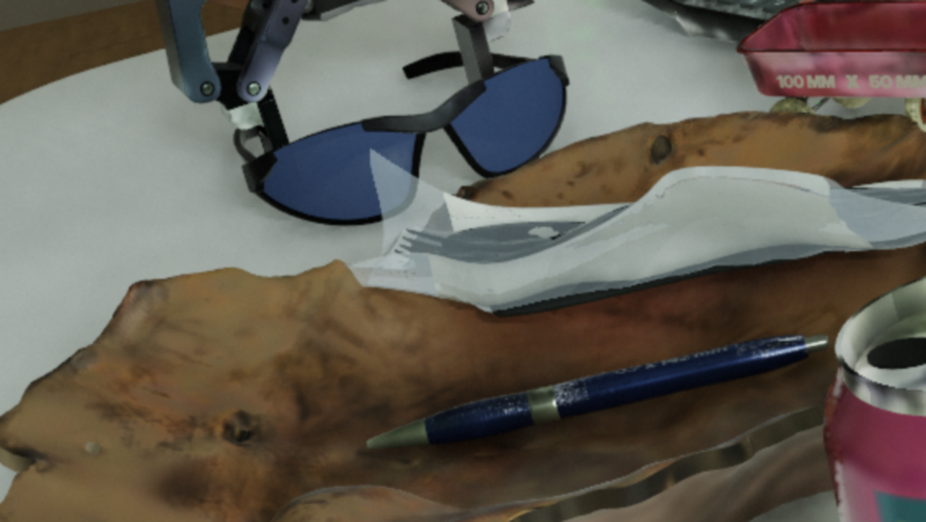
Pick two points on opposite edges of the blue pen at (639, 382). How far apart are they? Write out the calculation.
Real span ≈ 14.2 cm
Edges: (367, 445), (829, 339)
Span in pixels = √((829 − 367)² + (445 − 339)²) = 474 px
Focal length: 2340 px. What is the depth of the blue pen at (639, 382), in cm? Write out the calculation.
Depth = focal length × real span / span in pixels = 2340 × 14.2 / 474 = 70.1 cm
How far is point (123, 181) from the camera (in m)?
1.020
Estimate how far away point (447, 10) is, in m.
1.142
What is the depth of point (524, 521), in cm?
58.7
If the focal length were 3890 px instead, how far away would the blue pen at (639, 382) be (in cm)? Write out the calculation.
Depth = focal length × real span / span in pixels = 3890 × 14.2 / 474 = 116.5 cm
